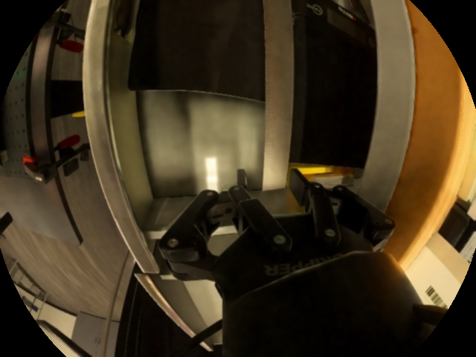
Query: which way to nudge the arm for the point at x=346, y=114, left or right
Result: Should be right.
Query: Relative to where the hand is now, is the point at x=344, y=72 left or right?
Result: Right, no doubt.
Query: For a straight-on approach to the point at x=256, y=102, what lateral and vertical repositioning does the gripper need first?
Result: Correction is 1.0 centimeters left and 7.1 centimeters up.
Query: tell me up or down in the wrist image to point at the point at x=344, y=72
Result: Shift up, then it points at the point at x=344, y=72.
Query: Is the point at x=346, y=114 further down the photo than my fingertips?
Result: No.
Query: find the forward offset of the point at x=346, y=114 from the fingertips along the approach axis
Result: I'd say 1.2 centimeters.
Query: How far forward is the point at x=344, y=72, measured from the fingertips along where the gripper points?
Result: 1.0 centimeters or so.
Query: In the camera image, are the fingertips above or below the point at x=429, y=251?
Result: The fingertips appear above the point at x=429, y=251 in the camera image.
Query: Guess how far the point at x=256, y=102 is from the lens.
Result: Its depth is about 15.6 centimeters.
